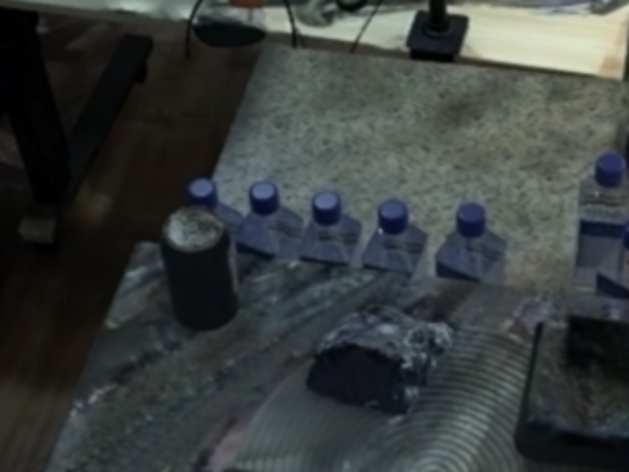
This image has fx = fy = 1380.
Does the camera see the dark irregular chunk at (x=401, y=346) at a greater distance than the surface at (x=282, y=139)?
Options: Yes | No
Answer:
No
I'd like the distance from the camera to the surface at (x=270, y=74).
Options: 183 centimeters | 123 centimeters
Answer:
183 centimeters
Which has the larger depth value, the dark rounded square block at (x=603, y=415) or the surface at (x=540, y=1)?
Options: the dark rounded square block at (x=603, y=415) | the surface at (x=540, y=1)
Answer:
the surface at (x=540, y=1)
